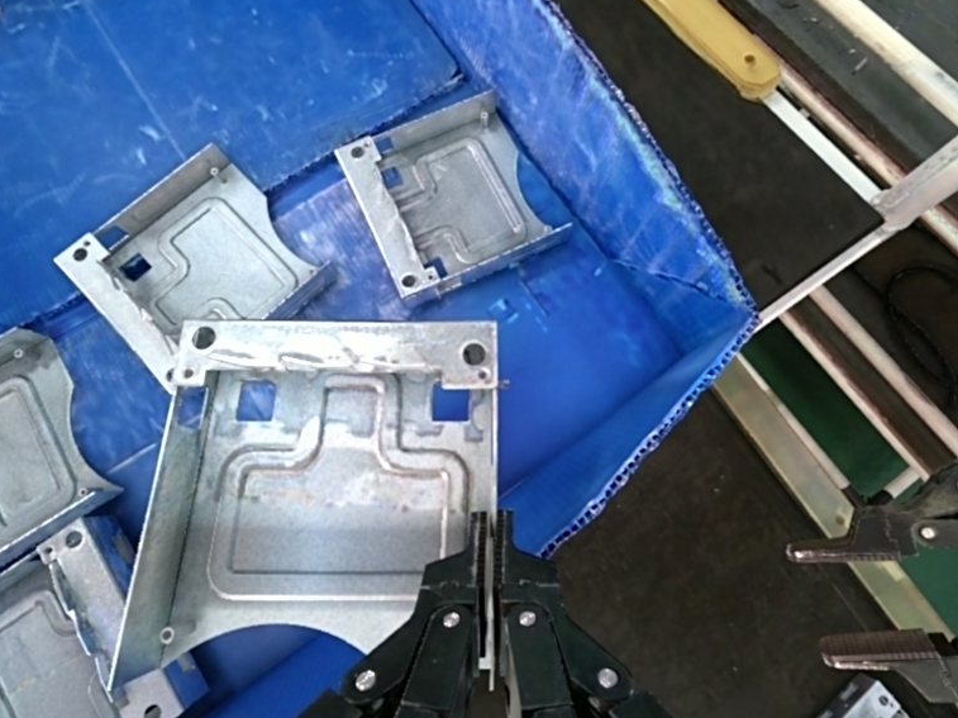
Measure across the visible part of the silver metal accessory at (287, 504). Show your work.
Real size ≈ 11.3 cm
Edges: (149, 503), (496, 506)
Size in pixels = √((496 - 149)² + (506 - 503)²) = 347 px
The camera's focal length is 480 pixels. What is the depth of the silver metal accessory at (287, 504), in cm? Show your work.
Depth = focal length · real size / size in pixels = 480 · 11.3 / 347 = 15.6 cm
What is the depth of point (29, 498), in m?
0.27
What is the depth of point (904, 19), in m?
0.69
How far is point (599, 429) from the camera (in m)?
0.28
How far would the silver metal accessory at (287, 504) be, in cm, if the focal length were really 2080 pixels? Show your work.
Depth = focal length · real size / size in pixels = 2080 · 11.3 / 347 = 67.7 cm
